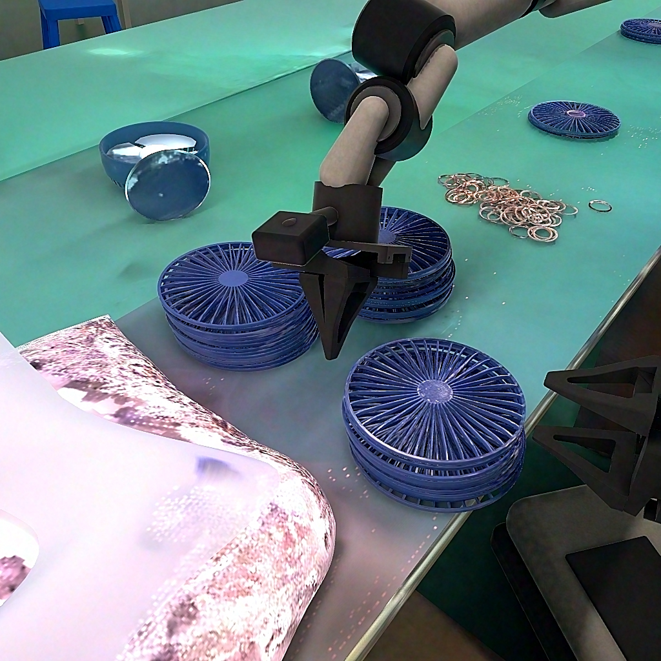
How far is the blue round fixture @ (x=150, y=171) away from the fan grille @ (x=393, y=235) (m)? 0.299
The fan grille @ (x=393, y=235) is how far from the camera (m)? 0.725
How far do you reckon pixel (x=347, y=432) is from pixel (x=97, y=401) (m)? 0.194
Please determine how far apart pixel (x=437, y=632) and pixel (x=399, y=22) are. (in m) 0.656
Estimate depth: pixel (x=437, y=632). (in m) 0.794
